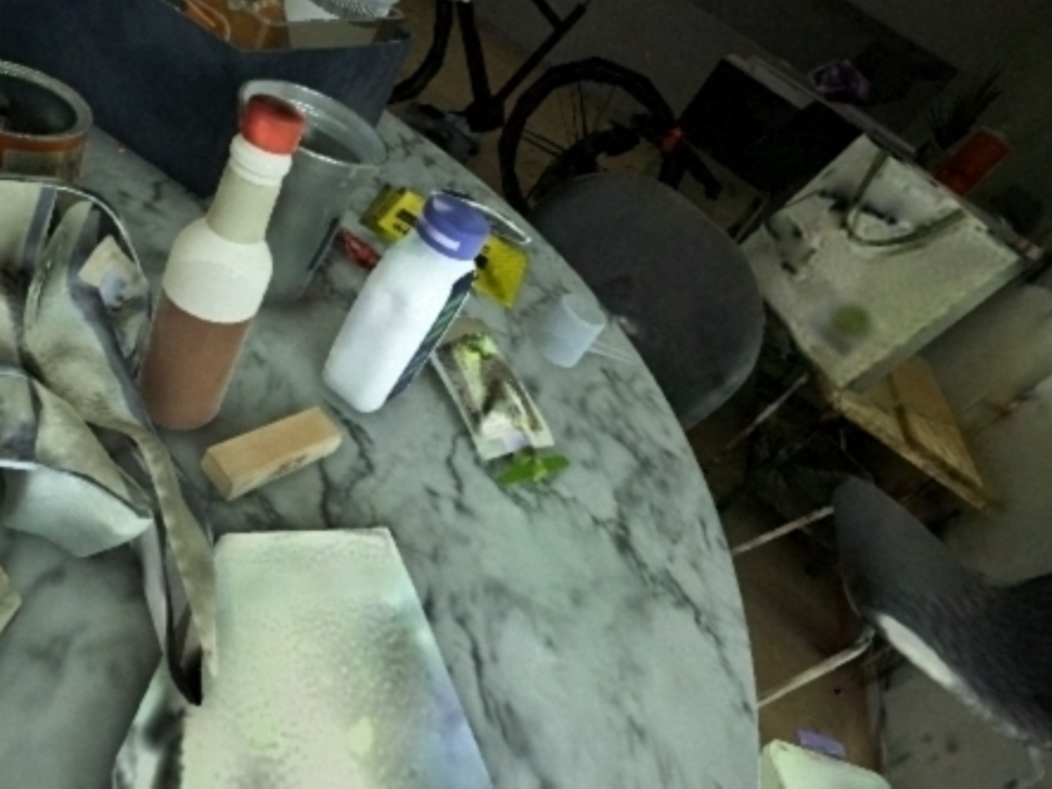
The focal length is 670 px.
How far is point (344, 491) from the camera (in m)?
0.375
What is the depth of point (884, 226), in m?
1.574
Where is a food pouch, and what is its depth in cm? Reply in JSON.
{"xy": [491, 401], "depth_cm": 46.3}
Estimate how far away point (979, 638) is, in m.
1.173
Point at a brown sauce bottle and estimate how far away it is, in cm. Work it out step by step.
Pixel: (204, 261)
Edge pixels: (166, 268), (261, 300)
Size in pixels = √((261 - 166)² + (300 - 268)²) = 100 px
True size ≈ 4.3 cm
Distance = focal length × true size / size in pixels = 670 × 4.3 / 100 = 28.8 cm
